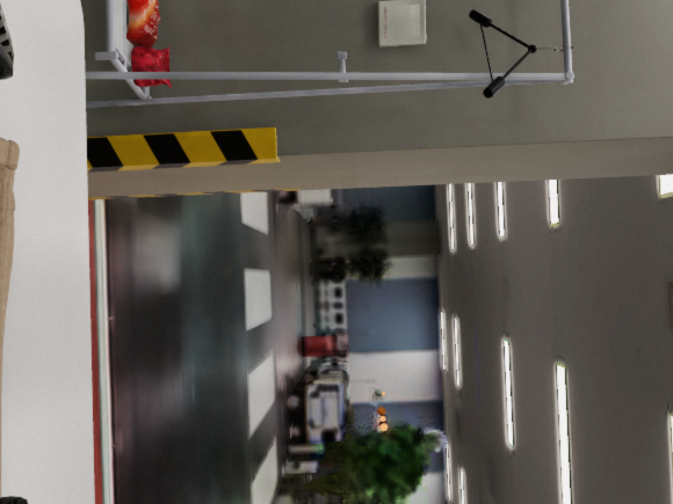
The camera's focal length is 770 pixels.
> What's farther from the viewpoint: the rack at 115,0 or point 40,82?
The rack at 115,0.
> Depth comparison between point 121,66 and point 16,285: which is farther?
Point 121,66.
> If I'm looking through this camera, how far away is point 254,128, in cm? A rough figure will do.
212 cm.
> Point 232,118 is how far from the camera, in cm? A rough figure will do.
213 cm.
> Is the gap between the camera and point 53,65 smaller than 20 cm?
No.
